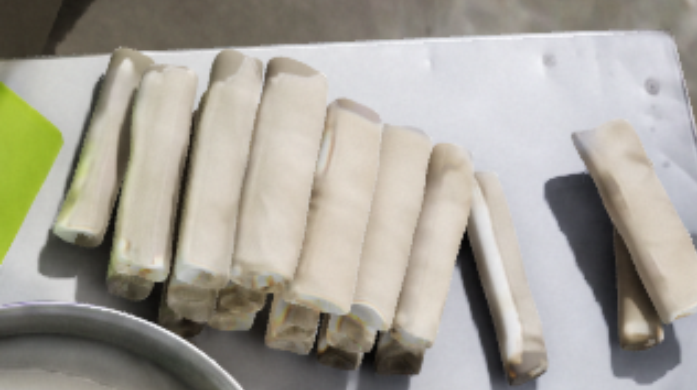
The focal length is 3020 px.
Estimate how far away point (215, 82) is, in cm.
132.4
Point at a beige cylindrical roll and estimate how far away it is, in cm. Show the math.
Position in the image: (272, 232)
Endpoints: (258, 290), (299, 62)
Apparent span = sqrt((299 - 258)**2 + (290 - 62)**2) = 232 px
Real span ~ 10.5 cm
Depth = focal length * real span / apparent span = 3020 * 10.5 / 232 = 136.7 cm
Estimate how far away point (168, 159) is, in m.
1.319
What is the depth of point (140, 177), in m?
1.312
